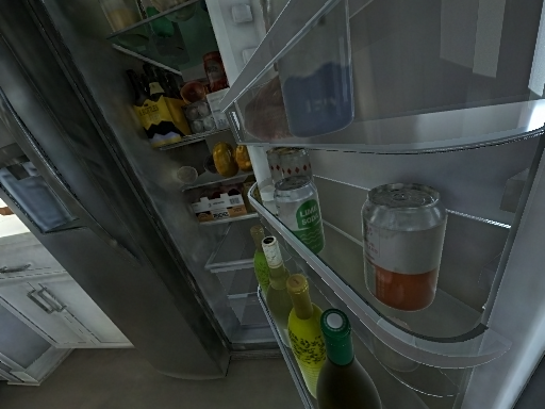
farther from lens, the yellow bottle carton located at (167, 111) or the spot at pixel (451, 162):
the yellow bottle carton located at (167, 111)
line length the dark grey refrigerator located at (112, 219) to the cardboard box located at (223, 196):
369 mm
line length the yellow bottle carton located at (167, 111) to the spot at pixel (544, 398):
840 mm
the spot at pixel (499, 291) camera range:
91 mm
